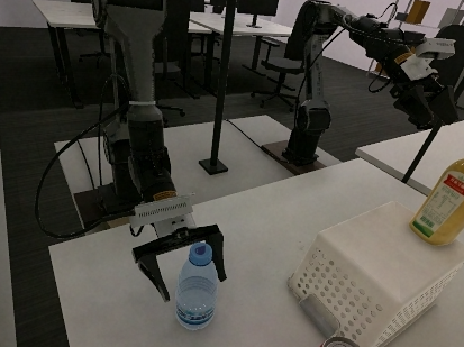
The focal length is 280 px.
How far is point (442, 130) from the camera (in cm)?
137.1
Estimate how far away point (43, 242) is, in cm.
148.7
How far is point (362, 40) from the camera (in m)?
0.67
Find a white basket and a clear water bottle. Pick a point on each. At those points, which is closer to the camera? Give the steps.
White basket: pixel (363, 239), depth ≈ 46.8 cm
Clear water bottle: pixel (191, 275), depth ≈ 38.9 cm
Depths: 38.9 < 46.8
Closer to the camera: clear water bottle
